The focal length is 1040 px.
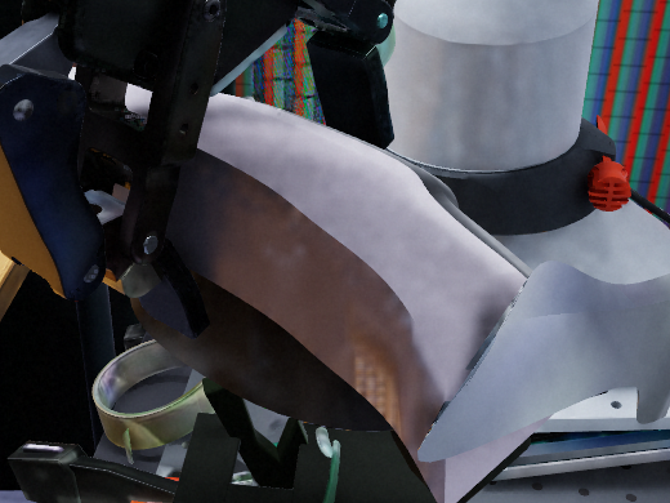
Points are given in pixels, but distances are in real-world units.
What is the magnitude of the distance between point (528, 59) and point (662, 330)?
223 mm

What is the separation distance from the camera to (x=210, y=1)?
23.2 centimetres

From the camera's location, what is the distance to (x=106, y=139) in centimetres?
24.9

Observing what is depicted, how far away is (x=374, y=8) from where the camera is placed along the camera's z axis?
0.289m

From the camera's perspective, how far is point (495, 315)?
0.253 metres

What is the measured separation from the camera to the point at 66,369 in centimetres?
153.1

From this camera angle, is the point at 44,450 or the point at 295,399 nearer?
the point at 295,399

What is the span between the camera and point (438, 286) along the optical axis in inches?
9.21

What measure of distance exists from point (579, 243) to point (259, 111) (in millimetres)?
308

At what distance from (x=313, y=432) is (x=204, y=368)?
0.140 meters

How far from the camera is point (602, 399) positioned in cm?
58.2

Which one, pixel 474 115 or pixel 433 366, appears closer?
pixel 433 366

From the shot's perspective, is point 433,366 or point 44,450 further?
point 44,450

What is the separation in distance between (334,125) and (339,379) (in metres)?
0.086

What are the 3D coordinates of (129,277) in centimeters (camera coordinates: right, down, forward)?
(-5.1, 0.7, 25.7)

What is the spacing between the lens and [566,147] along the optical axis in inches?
21.38

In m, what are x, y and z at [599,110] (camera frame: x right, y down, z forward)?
(0.339, -0.181, 1.385)
